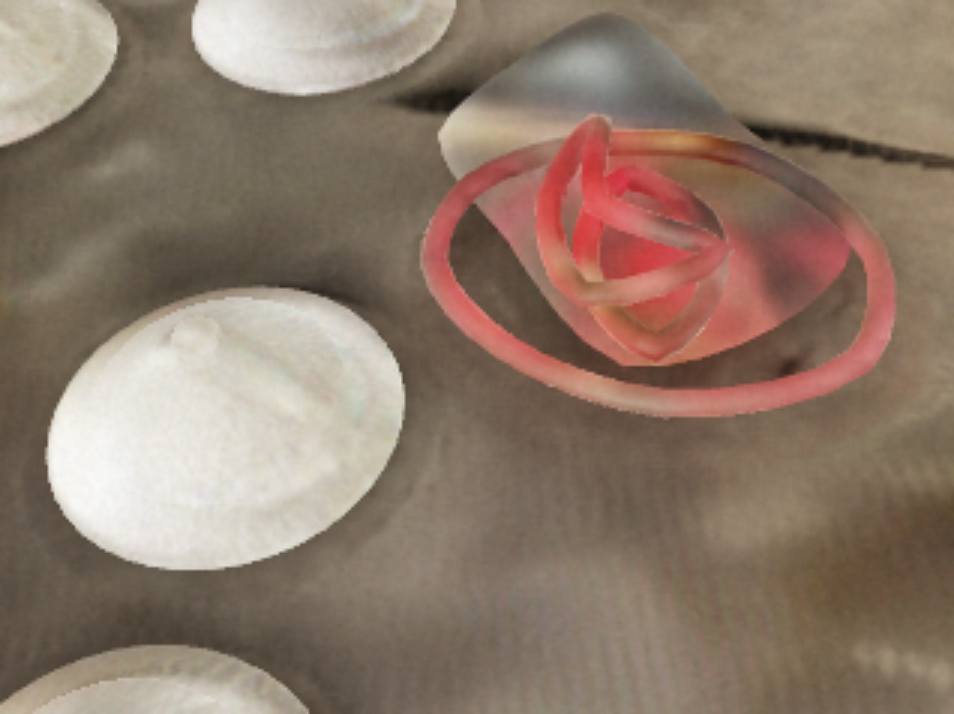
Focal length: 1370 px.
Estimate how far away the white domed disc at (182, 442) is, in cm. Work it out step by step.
Actual size ≈ 2.8 cm
Endpoints: (51, 486), (398, 370)
Size in pixels = √((398 - 51)² + (486 - 370)²) = 366 px
Distance = focal length × actual size / size in pixels = 1370 × 2.8 / 366 = 10.5 cm
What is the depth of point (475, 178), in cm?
12.1
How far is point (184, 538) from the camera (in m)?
0.100
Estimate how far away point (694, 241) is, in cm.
11.0
